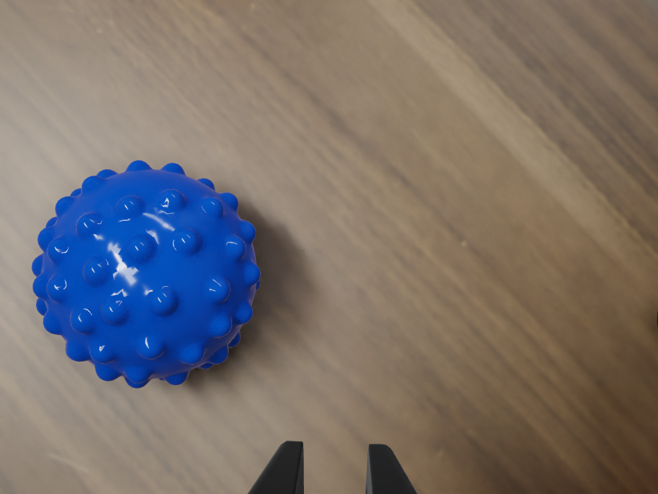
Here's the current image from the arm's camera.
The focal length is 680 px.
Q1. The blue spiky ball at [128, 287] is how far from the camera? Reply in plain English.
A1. In this image, the depth of the blue spiky ball at [128, 287] is roughly 6.5 inches.

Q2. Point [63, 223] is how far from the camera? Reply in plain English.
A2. In this image, the depth of point [63, 223] is roughly 6.9 inches.

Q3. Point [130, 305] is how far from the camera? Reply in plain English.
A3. In this image, the depth of point [130, 305] is roughly 6.5 inches.

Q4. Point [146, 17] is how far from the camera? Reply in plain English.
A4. In this image, the depth of point [146, 17] is roughly 9.2 inches.

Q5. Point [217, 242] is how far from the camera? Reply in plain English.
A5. In this image, the depth of point [217, 242] is roughly 6.9 inches.

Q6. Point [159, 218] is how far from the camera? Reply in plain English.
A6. In this image, the depth of point [159, 218] is roughly 6.7 inches.

